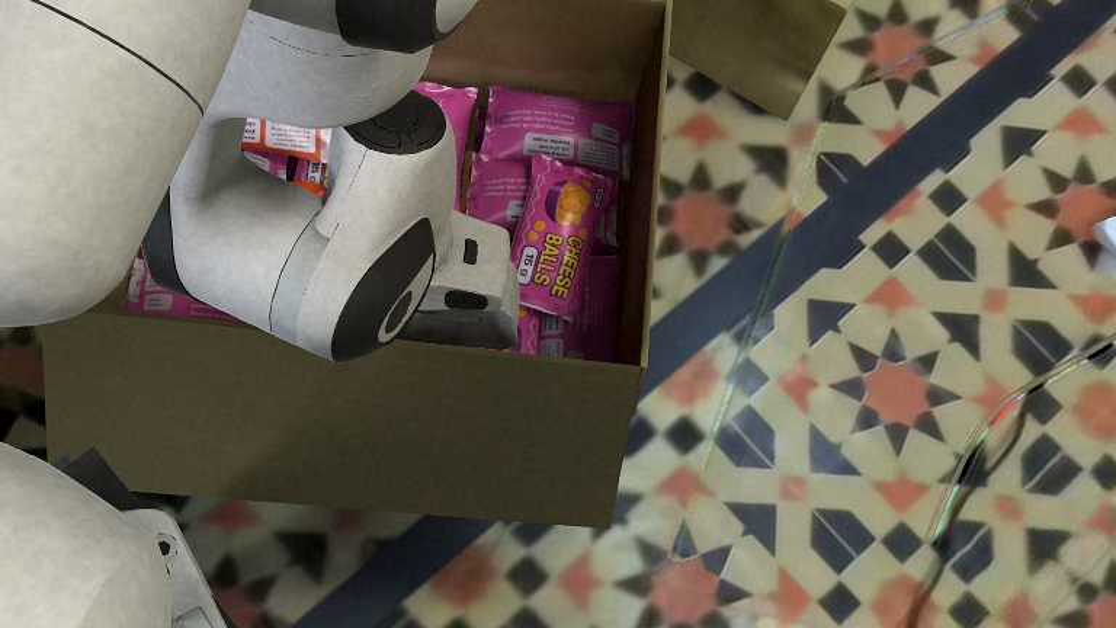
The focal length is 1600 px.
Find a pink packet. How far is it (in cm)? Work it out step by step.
Pixel: (554, 250)
Opposite edges: (533, 308), (574, 167)
Span in pixels = sqrt((574 - 533)**2 + (308 - 167)**2) = 147 px
Physical span ~ 12.9 cm
Depth = focal length * physical span / span in pixels = 1600 * 12.9 / 147 = 140.4 cm
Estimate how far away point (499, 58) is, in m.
1.38
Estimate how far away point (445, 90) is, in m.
1.42
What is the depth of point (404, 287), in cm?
102.4
